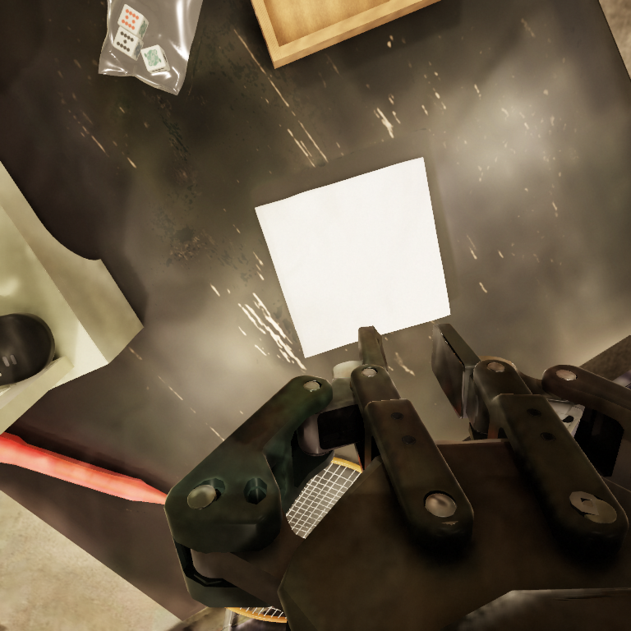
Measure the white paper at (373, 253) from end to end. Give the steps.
Actual size ≈ 16.5 cm
Edges: (279, 282), (436, 235)
Size in pixels = √((436 - 279)² + (282 - 235)²) = 164 px
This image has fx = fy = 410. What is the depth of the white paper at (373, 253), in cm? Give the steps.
Depth = focal length · actual size / size in pixels = 410 · 16.5 / 164 = 41.2 cm
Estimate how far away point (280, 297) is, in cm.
42.3
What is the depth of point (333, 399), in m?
0.124
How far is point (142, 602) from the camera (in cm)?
107.0
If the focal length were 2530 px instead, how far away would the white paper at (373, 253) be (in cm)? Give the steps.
Depth = focal length · actual size / size in pixels = 2530 · 16.5 / 164 = 254.5 cm
